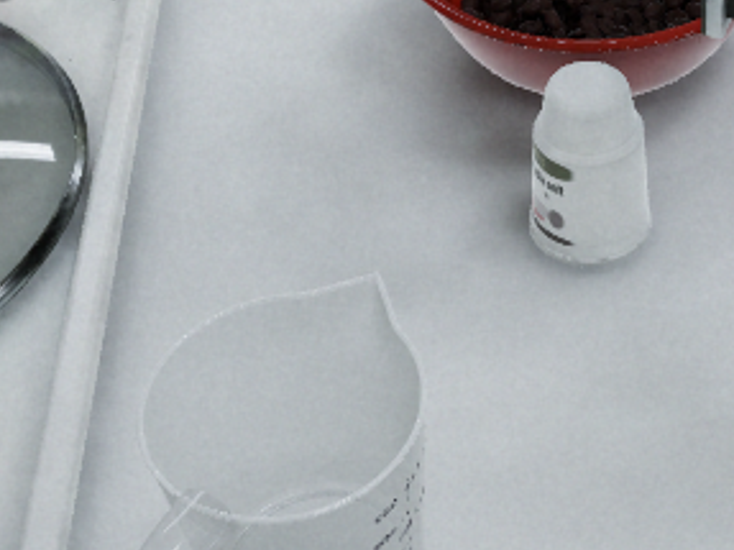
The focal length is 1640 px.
Tell me the distance from the viewpoint to the clear measuring cup near (349, 420). Give it in inches.
20.8 inches
I'd like the distance from the camera to the point at (722, 315). Give it in inches.
22.9 inches
Give me the direct distance from the clear measuring cup near (349, 420) to the point at (1, 367). Give it in inches.
5.7 inches
Using depth, how far is the point at (609, 543) from the point at (267, 272) in inches?
6.9 inches
Is the point at (54, 441) farther from the camera than the point at (658, 57), or is it the other way around?
The point at (658, 57)
What's the distance to the white bottle near (566, 193) from the camera position in inches?
22.9 inches
Report the point-to-point distance between the point at (658, 57) and the white bottle near (566, 193). Give it in inches.
3.0 inches
From where this photo was taken, how far away is the point at (681, 251) in inches?
23.8 inches
